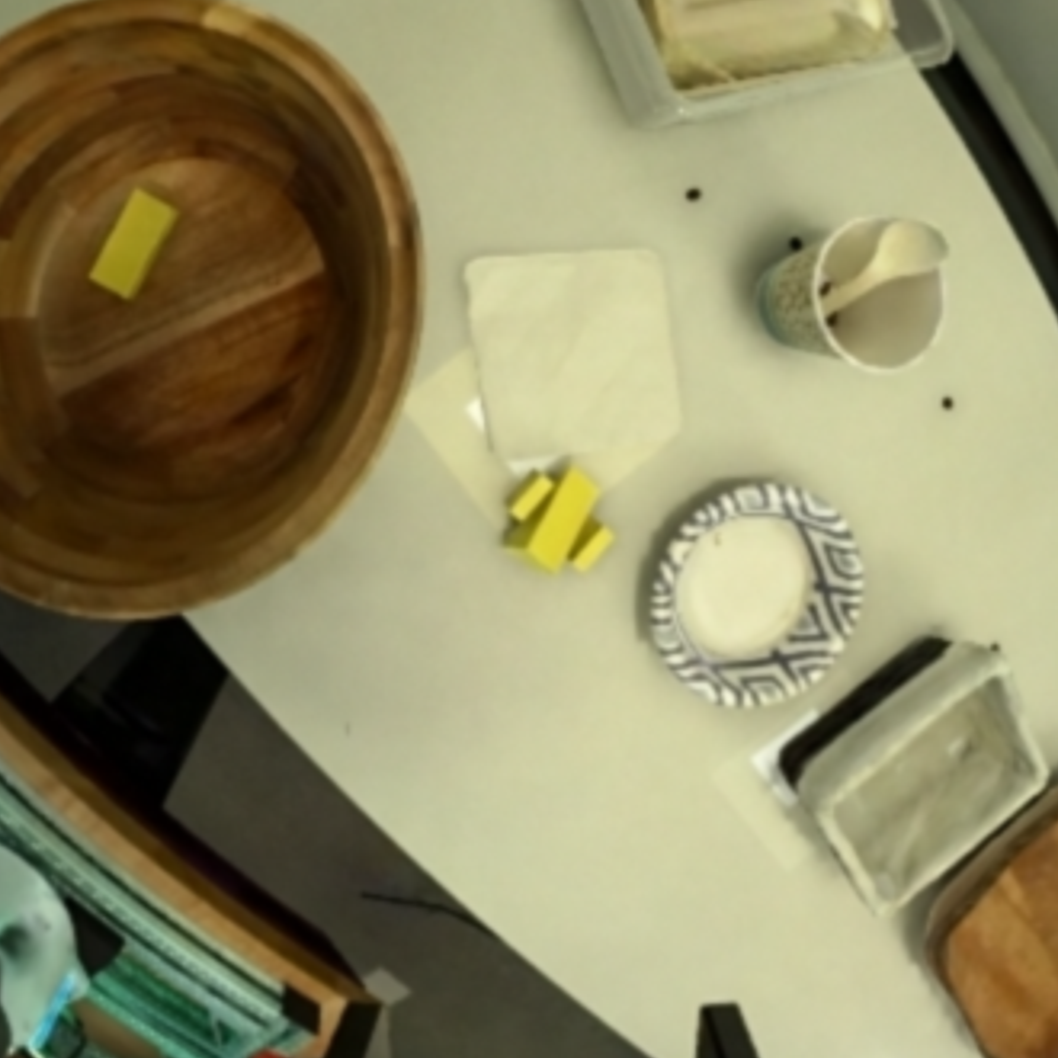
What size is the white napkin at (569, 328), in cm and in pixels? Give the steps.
Real size ≈ 12.6 cm
Edges: (560, 253), (586, 451)
Apparent size = √((586 − 560)² + (451 − 253)²) = 200 px
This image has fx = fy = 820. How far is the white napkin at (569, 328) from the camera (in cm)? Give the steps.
Depth = focal length × real size / apparent size = 820 × 12.6 / 200 = 51.7 cm
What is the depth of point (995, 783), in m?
0.548
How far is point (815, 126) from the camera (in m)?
0.516
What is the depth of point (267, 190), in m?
0.443
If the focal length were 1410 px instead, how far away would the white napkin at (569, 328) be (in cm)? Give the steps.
Depth = focal length × real size / apparent size = 1410 × 12.6 / 200 = 88.8 cm
